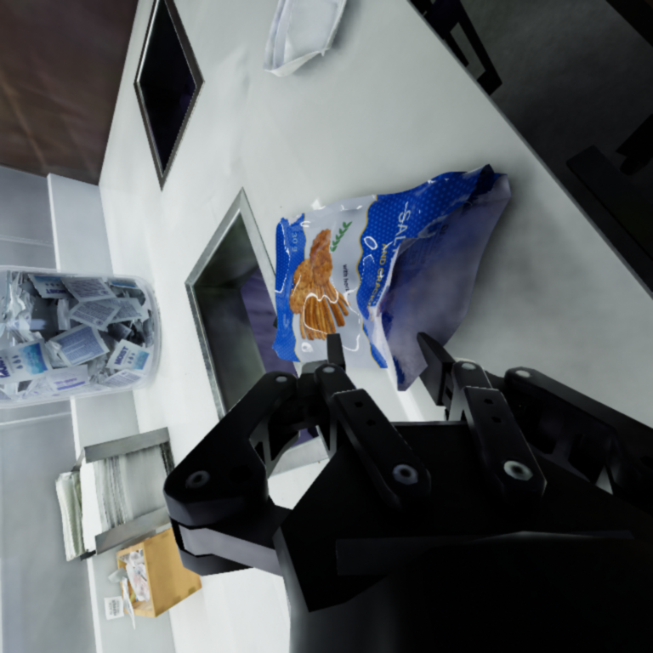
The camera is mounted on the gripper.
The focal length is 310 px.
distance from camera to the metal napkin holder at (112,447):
456 mm.
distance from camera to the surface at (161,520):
448 mm.
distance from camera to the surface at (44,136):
703 mm.
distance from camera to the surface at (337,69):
239 mm.
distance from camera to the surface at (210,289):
456 mm.
